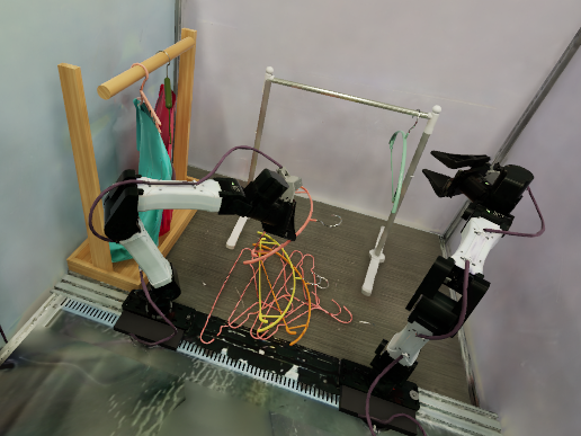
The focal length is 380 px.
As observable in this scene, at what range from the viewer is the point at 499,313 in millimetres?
1167

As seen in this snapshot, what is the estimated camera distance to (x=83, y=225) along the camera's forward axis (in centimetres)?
108.2

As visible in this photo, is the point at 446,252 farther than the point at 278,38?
Yes

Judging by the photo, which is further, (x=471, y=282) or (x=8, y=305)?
(x=8, y=305)

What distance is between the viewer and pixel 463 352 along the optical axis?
3.932 feet

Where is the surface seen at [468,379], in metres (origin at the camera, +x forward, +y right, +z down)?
(1.130, 0.482, 0.445)

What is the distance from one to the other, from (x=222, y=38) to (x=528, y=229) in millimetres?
1135

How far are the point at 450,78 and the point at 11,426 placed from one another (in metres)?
1.522

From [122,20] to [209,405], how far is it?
3.380 feet

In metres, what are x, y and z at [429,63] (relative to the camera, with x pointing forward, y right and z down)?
(1.269, 0.434, -0.496)

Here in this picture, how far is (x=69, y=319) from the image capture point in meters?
0.939

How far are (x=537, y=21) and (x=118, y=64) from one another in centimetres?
120.2

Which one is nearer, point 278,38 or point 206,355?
point 206,355

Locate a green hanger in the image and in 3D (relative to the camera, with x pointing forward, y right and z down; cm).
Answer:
(398, 193), at (103.2, 27.3, -6.6)

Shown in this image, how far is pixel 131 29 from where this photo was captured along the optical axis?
1.030 metres

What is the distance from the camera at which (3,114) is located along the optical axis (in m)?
0.679

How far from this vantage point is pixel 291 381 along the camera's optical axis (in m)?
0.975

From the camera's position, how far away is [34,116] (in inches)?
29.91
